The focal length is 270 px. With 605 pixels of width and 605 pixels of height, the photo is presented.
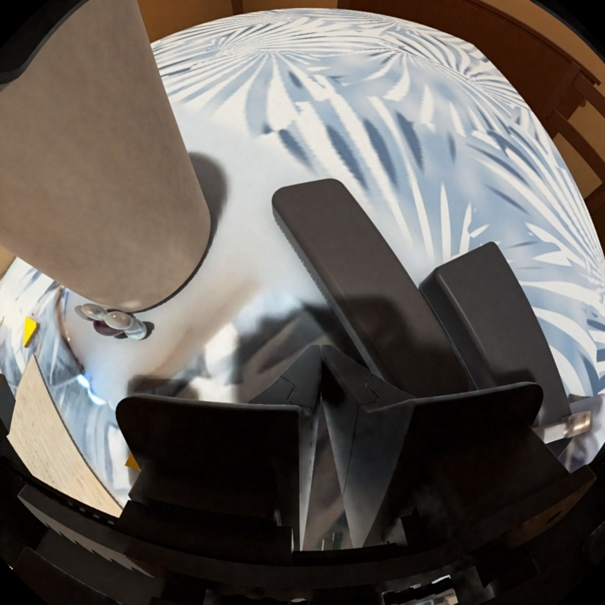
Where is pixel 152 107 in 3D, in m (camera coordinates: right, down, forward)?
(-0.047, -0.060, 0.060)

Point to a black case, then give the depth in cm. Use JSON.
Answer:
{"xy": [484, 325], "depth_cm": 10.1}

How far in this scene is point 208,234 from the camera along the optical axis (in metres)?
0.133

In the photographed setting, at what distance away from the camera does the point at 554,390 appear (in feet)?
0.299

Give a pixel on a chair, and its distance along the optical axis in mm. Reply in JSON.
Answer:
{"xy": [546, 113], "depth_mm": 483}

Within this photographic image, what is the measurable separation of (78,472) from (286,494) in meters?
0.150

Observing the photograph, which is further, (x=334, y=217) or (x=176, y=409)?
(x=334, y=217)

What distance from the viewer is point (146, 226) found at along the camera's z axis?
0.274 ft

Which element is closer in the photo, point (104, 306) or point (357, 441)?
point (357, 441)

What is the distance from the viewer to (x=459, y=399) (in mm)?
32

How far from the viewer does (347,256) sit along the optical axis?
0.115 meters

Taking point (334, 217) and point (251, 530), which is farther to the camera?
point (334, 217)

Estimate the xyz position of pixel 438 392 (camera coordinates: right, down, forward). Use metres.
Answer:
(0.055, 0.036, 0.097)

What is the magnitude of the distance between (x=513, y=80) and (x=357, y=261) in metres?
1.733

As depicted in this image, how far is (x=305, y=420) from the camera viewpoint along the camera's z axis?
41mm

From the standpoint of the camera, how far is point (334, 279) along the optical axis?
0.366ft

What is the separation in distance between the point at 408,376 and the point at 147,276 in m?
0.114

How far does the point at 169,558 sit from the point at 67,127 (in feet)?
0.278

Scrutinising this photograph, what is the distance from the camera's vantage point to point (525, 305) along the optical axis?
10.4 centimetres
